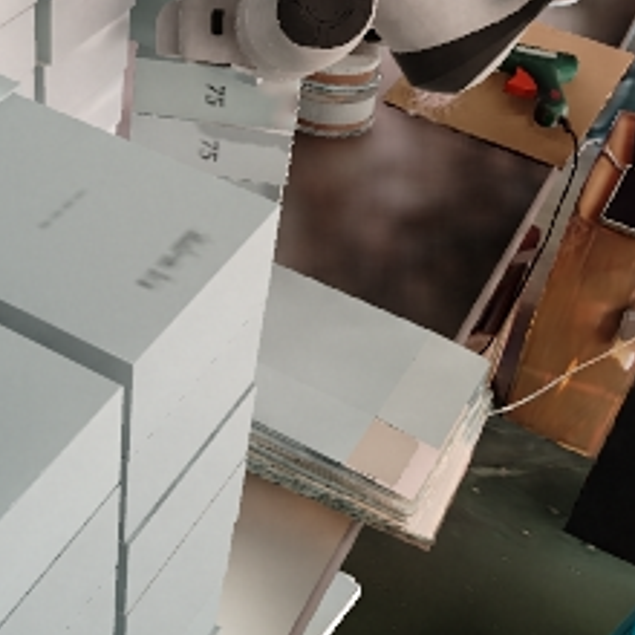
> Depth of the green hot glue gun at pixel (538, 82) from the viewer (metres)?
1.54 metres.
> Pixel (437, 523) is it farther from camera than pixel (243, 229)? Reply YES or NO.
YES.
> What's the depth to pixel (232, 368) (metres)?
0.63 metres.
